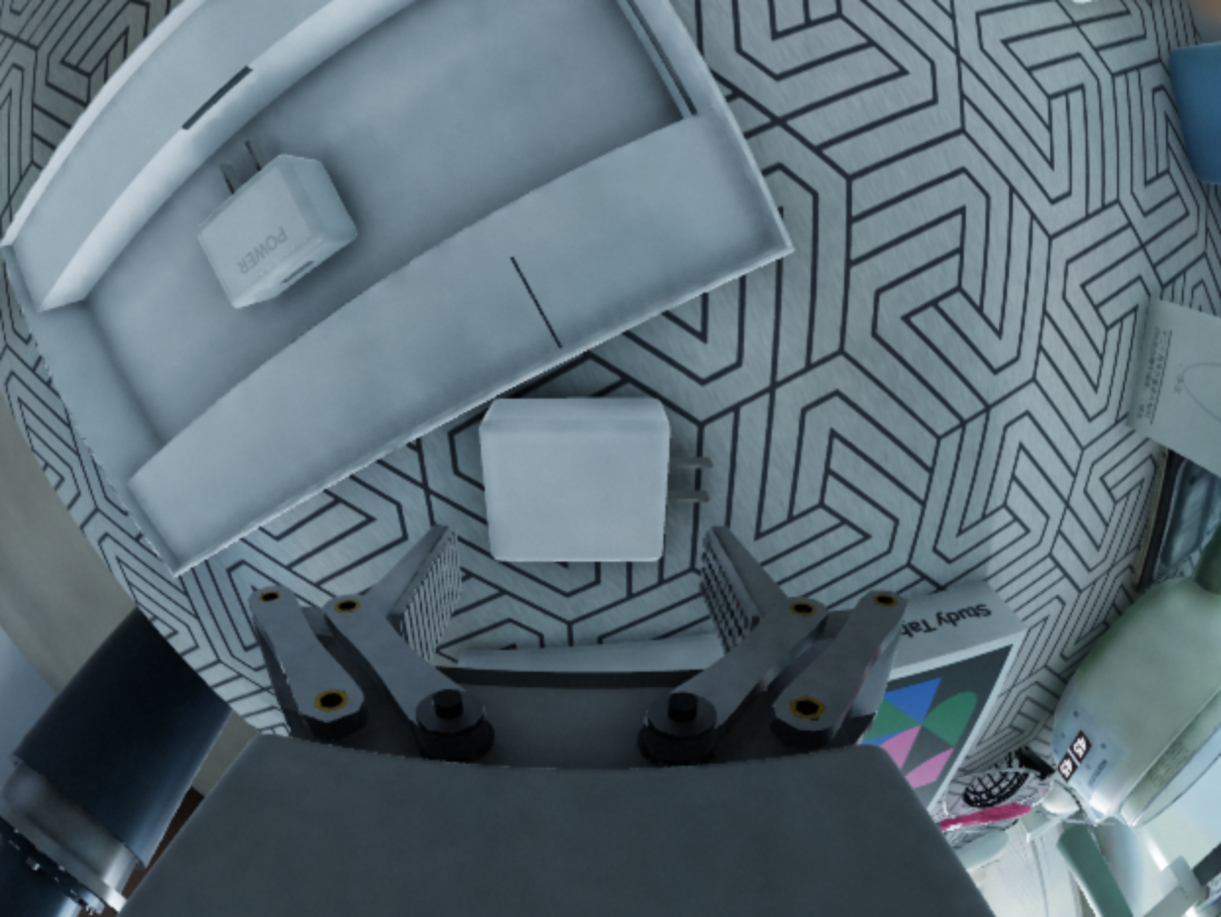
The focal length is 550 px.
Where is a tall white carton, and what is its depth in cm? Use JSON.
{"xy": [1194, 411], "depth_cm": 14.1}
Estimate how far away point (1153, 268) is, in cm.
15.8
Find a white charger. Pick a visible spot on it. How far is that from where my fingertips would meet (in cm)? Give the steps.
Where the fingertips would meet: pixel (580, 550), depth ~ 17.7 cm
White charger: pixel (550, 505), depth ~ 17.1 cm
Ahead = object depth - fingertip depth = 17.1 - 17.7 = -0.6 cm
Right of the fingertips ~ -0.9 cm
Down from the fingertips ~ -1.6 cm
Distance = sqrt(ahead**2 + right**2 + down**2) = sqrt((-0.6)**2 + (-0.9)**2 + (-1.6)**2) = 1.9 cm
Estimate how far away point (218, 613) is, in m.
0.227
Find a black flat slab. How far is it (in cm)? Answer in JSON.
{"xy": [1147, 574], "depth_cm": 21.6}
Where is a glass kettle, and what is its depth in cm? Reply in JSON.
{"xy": [1072, 829], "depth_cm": 17.6}
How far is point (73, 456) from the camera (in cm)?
19.5
